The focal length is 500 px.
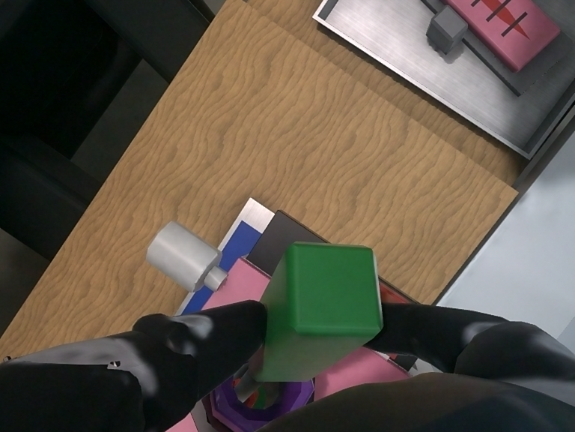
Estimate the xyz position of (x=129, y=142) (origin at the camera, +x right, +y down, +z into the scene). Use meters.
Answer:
(-0.371, -0.173, 1.163)

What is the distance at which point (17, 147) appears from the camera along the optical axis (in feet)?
1.989

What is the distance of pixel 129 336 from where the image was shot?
0.095 m

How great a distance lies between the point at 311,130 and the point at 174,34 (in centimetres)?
28.0

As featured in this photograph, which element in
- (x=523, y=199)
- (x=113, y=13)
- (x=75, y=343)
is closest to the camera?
(x=75, y=343)

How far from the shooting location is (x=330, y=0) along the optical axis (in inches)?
14.71

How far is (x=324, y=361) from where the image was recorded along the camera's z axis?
11.8cm

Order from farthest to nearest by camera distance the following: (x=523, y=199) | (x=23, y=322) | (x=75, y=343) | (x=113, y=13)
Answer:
(x=113, y=13), (x=23, y=322), (x=523, y=199), (x=75, y=343)

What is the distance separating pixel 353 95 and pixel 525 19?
13.0cm

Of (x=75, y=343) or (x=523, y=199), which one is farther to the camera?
(x=523, y=199)

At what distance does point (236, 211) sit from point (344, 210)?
0.079m

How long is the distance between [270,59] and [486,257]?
0.208 metres

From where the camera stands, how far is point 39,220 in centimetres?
58.3

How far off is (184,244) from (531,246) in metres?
0.249

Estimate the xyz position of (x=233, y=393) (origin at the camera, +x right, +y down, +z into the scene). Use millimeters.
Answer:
(-18, 60, 169)

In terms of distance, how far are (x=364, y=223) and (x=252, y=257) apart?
6.11 inches

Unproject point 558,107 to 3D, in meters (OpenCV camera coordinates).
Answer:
(0.193, -0.077, 0.355)

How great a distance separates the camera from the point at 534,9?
0.344 metres

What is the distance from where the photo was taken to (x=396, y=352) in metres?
0.110

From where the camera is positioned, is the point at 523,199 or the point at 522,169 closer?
the point at 523,199

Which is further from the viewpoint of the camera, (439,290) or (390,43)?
(390,43)

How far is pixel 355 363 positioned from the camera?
0.203m

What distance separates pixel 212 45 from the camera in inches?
14.50
